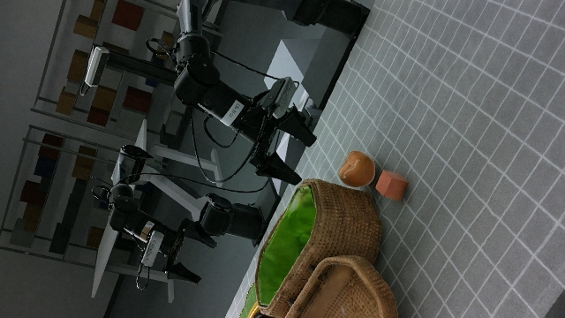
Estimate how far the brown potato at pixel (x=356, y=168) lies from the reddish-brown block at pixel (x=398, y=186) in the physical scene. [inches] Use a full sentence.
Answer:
distance from the reddish-brown block at pixel (x=398, y=186) to the brown potato at pixel (x=356, y=168) is roughly 3.8 inches
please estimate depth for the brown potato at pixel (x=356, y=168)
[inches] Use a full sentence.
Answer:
The z-distance from the camera to the brown potato at pixel (x=356, y=168) is 39.4 inches.
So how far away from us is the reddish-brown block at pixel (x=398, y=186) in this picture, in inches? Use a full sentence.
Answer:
From the viewpoint of this photo, the reddish-brown block at pixel (x=398, y=186) is 36.6 inches away.
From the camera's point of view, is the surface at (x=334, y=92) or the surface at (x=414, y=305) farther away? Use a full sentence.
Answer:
Of the surface at (x=414, y=305) and the surface at (x=334, y=92), the more distant from the viewpoint is the surface at (x=334, y=92).
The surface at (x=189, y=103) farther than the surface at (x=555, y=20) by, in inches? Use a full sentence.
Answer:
The additional distance from the camera to the surface at (x=189, y=103), beyond the surface at (x=555, y=20), is 8.0 inches.
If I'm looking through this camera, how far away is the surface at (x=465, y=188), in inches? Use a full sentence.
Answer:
The distance between the lens and the surface at (x=465, y=188) is 31.5 inches.
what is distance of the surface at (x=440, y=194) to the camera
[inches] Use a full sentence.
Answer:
The surface at (x=440, y=194) has a depth from the camera of 33.5 inches.
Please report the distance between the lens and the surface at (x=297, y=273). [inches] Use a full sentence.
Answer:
The distance between the camera and the surface at (x=297, y=273) comes out to 37.3 inches.
